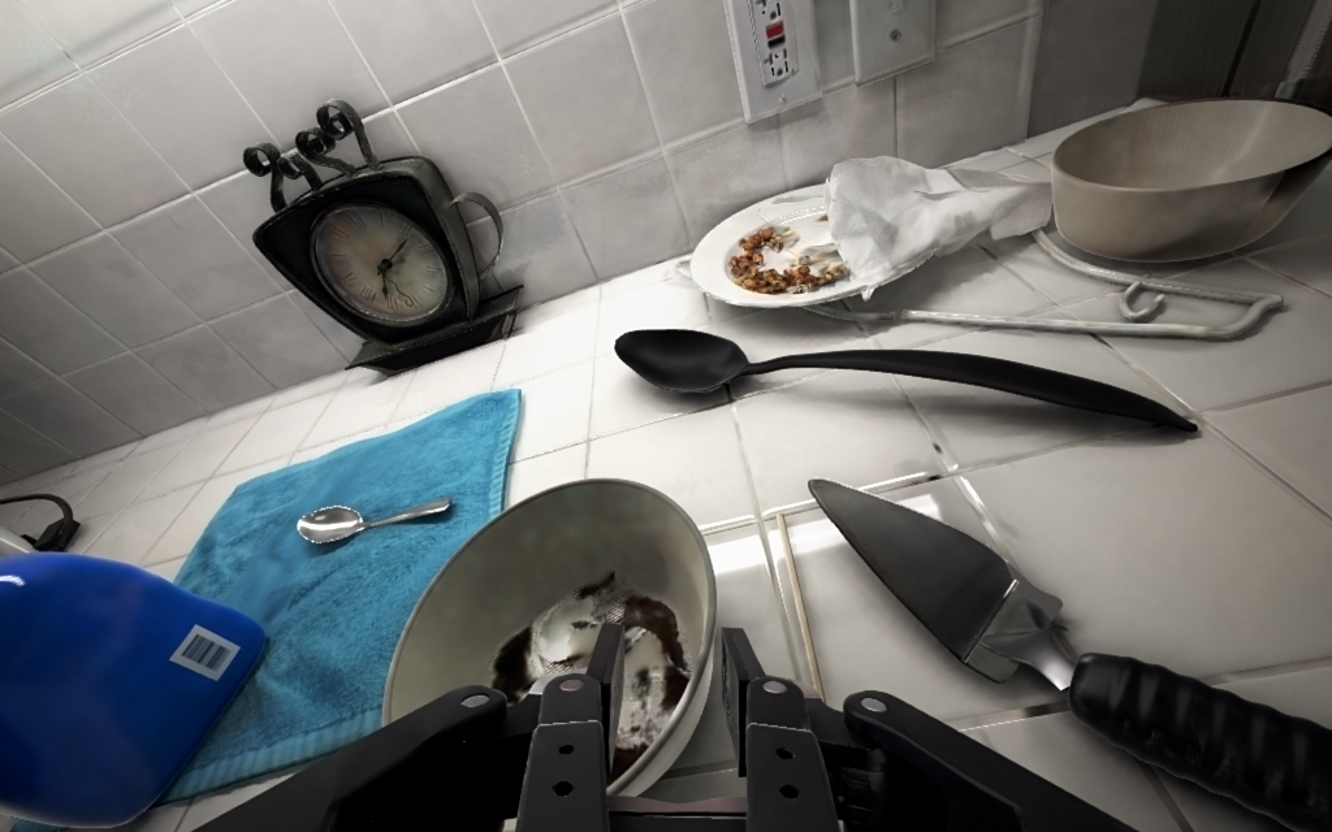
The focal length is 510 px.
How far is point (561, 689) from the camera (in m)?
0.107
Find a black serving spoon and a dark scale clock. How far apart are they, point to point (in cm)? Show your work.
Black serving spoon: pixel (666, 368), depth ≈ 40.8 cm
Dark scale clock: pixel (341, 258), depth ≈ 50.9 cm
Gap across the image ≈ 34.7 cm
Depth gap = 50.9 - 40.8 = 10.1 cm
Distance = √(gap across the image² + depth gap²) = √(34.7² + 10.1²) = 36.1 cm
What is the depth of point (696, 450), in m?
0.346
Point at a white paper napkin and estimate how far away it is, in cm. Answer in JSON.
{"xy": [876, 241], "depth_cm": 37.6}
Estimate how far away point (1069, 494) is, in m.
0.246
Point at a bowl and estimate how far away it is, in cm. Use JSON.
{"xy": [1255, 160], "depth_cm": 33.7}
